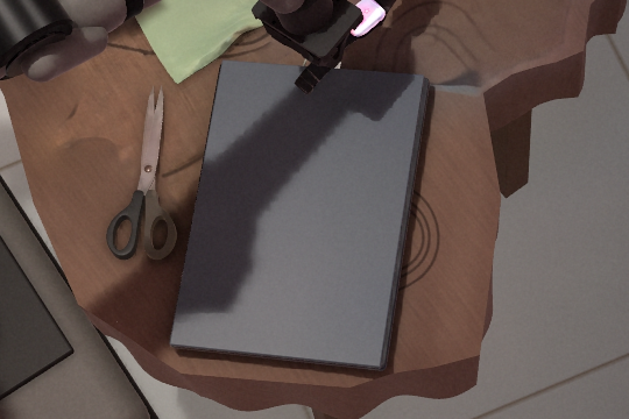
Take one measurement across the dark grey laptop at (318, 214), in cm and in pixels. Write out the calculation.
Actual size ≈ 22.9 cm
Endpoints: (197, 196), (407, 228)
Size in pixels = √((407 − 197)² + (228 − 196)²) = 212 px
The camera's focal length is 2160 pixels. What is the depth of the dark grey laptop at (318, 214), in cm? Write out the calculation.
Depth = focal length × actual size / size in pixels = 2160 × 22.9 / 212 = 233.3 cm
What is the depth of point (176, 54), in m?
2.39
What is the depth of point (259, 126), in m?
2.31
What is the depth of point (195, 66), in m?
2.38
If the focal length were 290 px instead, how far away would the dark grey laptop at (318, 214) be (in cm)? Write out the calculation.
Depth = focal length × actual size / size in pixels = 290 × 22.9 / 212 = 31.3 cm
